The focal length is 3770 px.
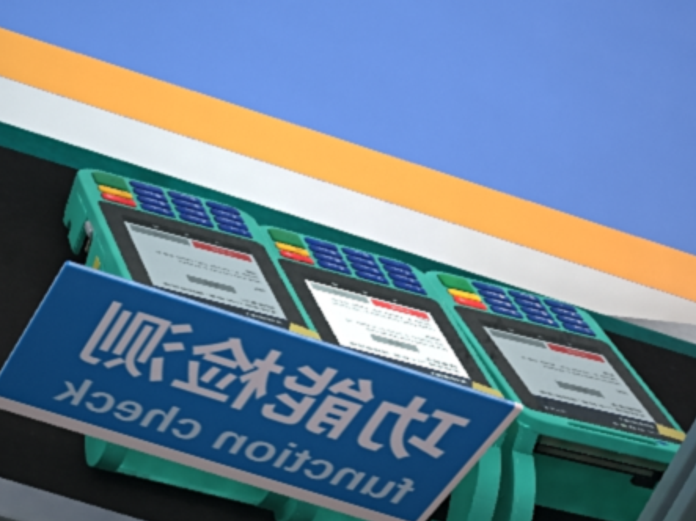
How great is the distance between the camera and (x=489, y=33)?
3300mm

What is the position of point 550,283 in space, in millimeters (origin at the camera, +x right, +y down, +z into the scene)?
(162, 18, 3009)

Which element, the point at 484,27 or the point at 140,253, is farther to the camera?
the point at 484,27

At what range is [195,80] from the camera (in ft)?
9.969

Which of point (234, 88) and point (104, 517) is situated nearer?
point (104, 517)

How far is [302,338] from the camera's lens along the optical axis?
97.4 cm

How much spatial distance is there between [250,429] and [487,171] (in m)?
2.100

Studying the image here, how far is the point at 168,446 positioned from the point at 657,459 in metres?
0.400

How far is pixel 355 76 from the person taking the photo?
3.148m

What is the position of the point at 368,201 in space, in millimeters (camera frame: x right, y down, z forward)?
(16, -47, 2997)

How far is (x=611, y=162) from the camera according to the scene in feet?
10.515

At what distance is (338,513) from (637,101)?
195.9cm

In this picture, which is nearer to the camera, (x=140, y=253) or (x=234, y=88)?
(x=140, y=253)

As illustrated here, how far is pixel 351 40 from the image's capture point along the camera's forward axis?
3193 millimetres

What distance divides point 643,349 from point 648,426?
0.494 feet

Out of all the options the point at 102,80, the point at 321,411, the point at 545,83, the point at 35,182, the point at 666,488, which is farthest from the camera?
the point at 545,83

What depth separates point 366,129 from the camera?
3086 millimetres

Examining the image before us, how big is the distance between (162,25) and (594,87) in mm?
427

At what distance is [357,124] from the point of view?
3.086m

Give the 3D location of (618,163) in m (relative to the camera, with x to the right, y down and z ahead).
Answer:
(0.230, -0.082, 3.207)

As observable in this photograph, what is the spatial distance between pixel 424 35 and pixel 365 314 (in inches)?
72.56

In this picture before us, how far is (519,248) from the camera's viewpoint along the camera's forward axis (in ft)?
9.947

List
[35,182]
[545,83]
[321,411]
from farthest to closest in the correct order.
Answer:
[545,83] > [35,182] > [321,411]
